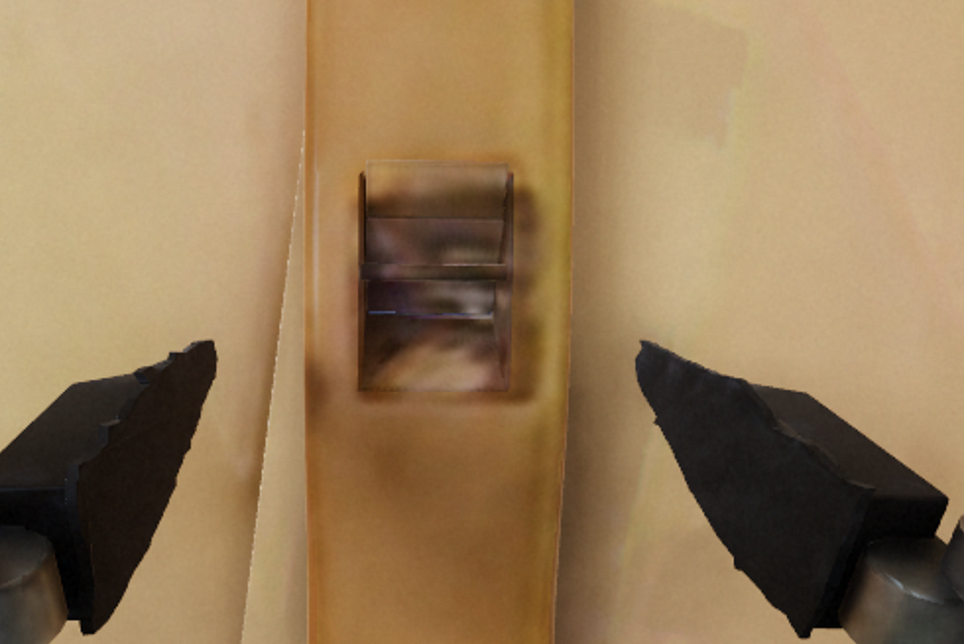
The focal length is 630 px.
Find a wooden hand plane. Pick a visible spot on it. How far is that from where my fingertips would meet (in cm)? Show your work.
Where the fingertips would meet: at (425, 341), depth ≈ 13.3 cm
Wooden hand plane: at (396, 579), depth ≈ 13.3 cm
Forward = object depth - fingertip depth = 13.3 - 13.3 = 0.0 cm
Right of the fingertips ≈ -0.6 cm
Down from the fingertips ≈ 5.1 cm
Distance = √(forward² + right² + down²) = √(0.0² + (-0.6)² + 5.1²) = 5.1 cm
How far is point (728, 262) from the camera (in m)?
0.16
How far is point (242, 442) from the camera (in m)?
0.17
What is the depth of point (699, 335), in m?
0.16
